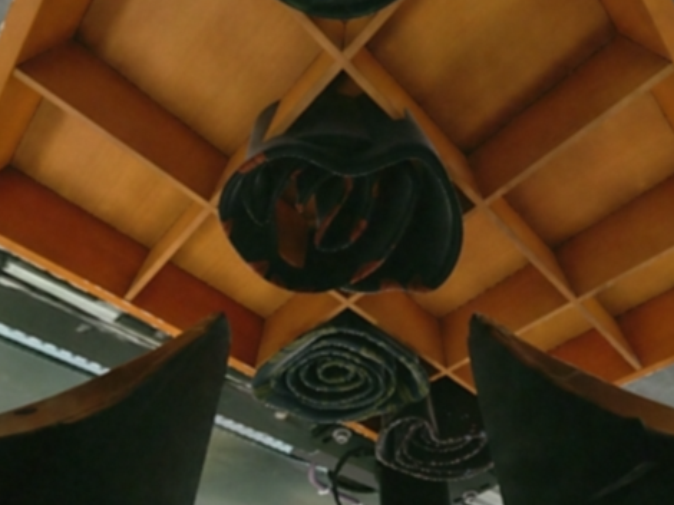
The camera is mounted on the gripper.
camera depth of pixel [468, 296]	11 inches
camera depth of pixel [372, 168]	6 inches
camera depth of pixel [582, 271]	9 inches
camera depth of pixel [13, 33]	6 inches
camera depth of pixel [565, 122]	7 inches
